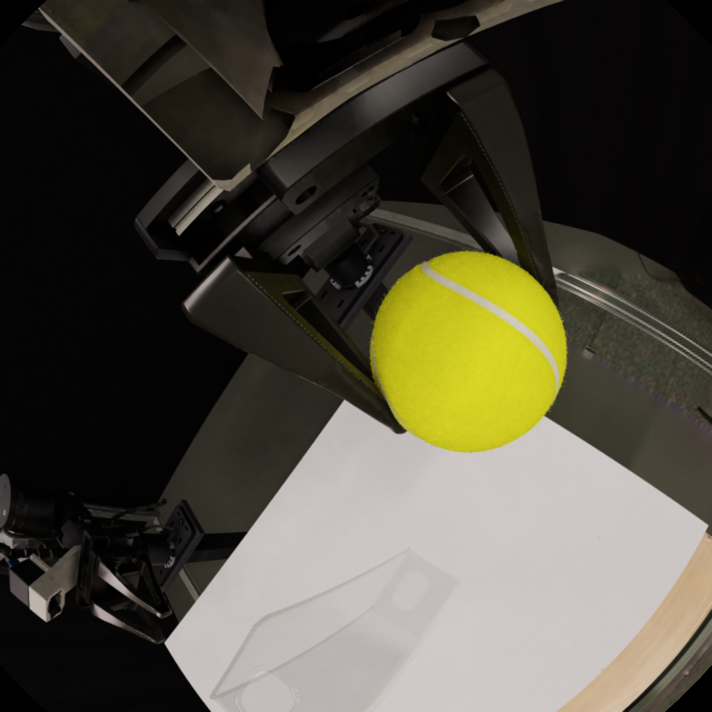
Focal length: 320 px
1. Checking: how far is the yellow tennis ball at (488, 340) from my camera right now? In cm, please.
The yellow tennis ball at (488, 340) sits about 7.2 cm away.
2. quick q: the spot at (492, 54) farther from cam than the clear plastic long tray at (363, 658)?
Yes
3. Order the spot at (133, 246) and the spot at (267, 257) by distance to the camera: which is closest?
The spot at (267, 257), it seems.
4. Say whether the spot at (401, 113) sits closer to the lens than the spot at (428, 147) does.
Yes
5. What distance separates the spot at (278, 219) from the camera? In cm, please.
Around 10.0 cm.
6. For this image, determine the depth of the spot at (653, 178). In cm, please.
About 58.3 cm.
